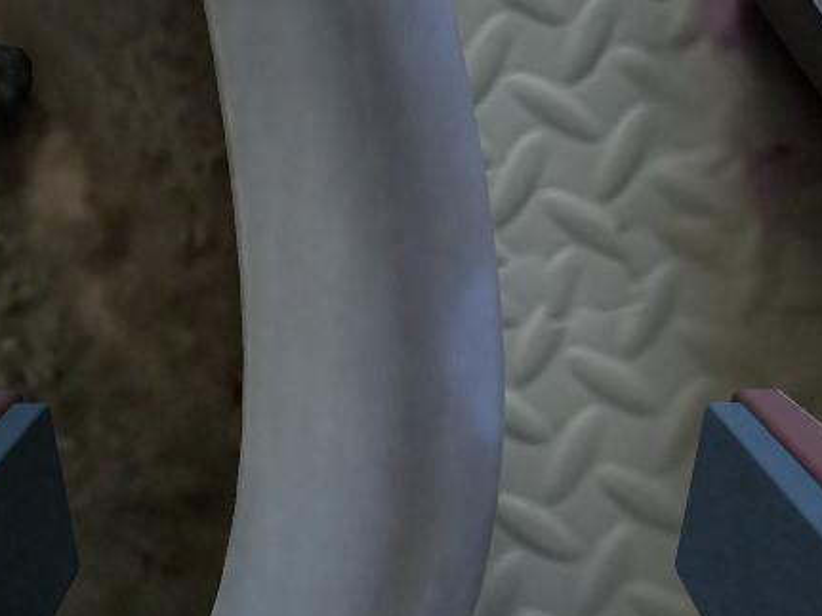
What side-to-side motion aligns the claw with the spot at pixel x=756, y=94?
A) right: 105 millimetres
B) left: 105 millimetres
A)
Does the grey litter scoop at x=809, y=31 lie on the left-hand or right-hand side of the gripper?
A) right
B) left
A)
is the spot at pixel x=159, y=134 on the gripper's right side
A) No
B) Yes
A)
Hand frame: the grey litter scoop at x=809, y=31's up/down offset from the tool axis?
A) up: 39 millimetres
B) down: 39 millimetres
A)
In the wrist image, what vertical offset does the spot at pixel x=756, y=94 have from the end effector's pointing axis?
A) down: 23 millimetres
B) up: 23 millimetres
B)
